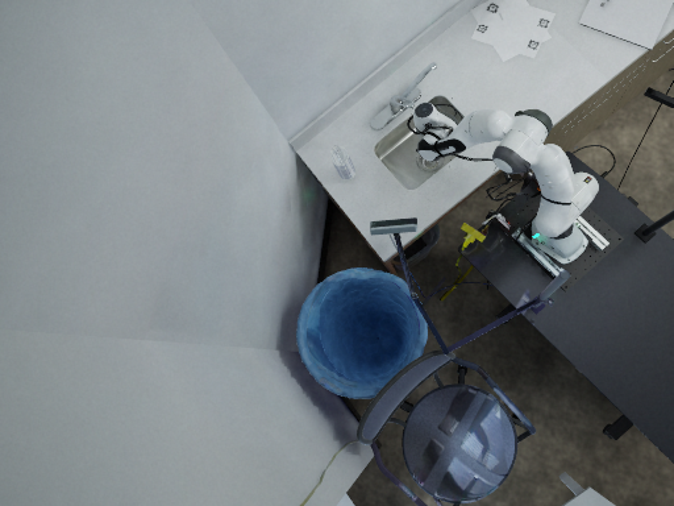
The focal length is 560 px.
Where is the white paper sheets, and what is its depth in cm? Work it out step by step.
Position in the image: (500, 20)
Edge pixels: (481, 16), (544, 36)
Size in pixels = √((544 − 481)² + (36 − 16)²) = 66 px
Real size ≈ 27.6 cm
Distance = focal length × real size / size in pixels = 560 × 27.6 / 66 = 234.2 cm
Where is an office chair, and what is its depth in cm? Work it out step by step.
Position in the image: (478, 446)
Edge pixels: (394, 483), (494, 382)
Size in pixels = √((494 − 394)² + (483 − 382)²) = 142 px
Real size ≈ 57.9 cm
Distance = focal length × real size / size in pixels = 560 × 57.9 / 142 = 228.3 cm
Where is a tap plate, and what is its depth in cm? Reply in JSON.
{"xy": [386, 116], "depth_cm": 237.2}
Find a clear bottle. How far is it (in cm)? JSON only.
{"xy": [344, 166], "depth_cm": 219.6}
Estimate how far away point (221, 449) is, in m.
1.324
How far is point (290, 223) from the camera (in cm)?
248.0
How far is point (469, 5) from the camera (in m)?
2.372
